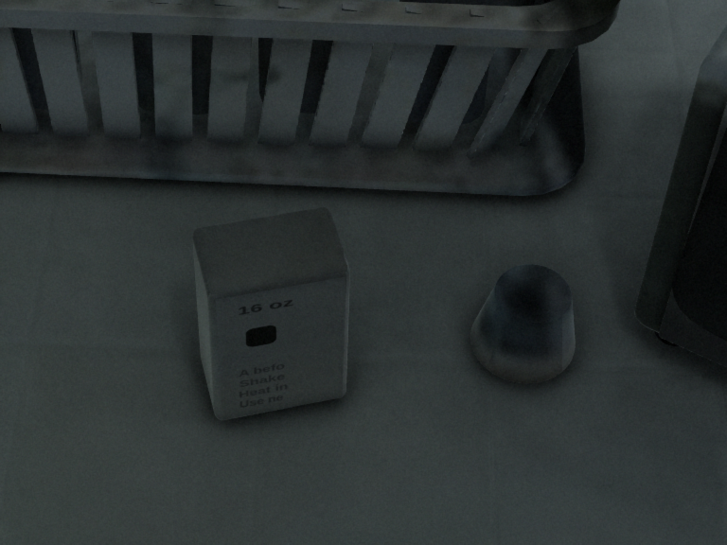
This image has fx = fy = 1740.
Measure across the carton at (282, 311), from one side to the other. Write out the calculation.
Actual size ≈ 7.2 cm
Edges: (198, 325), (349, 301)
Apparent size = √((349 - 198)² + (325 - 301)²) = 153 px
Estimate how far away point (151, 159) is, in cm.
89.8
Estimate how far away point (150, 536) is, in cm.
76.6
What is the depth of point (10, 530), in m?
0.764
